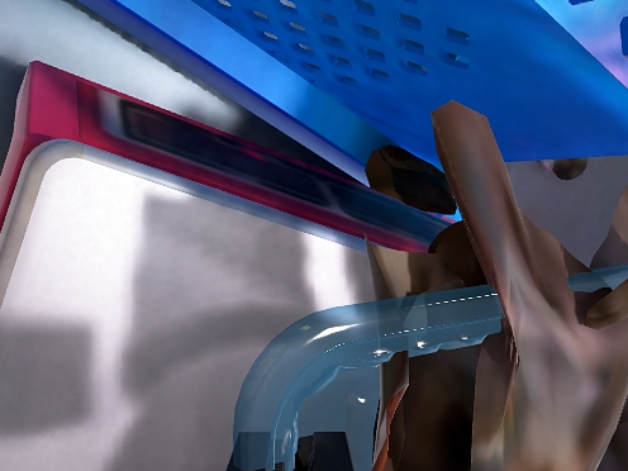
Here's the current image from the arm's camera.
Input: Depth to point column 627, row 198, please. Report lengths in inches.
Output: 7.1in from the camera.
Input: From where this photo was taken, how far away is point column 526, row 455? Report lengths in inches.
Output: About 5.7in from the camera.
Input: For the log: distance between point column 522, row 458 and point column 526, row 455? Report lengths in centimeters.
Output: It's about 0.1cm.
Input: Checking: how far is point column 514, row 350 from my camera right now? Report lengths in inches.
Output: 5.7in, roughly.
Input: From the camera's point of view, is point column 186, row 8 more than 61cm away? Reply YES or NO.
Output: NO
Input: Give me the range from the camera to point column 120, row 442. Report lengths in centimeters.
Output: Its depth is about 21.0cm.
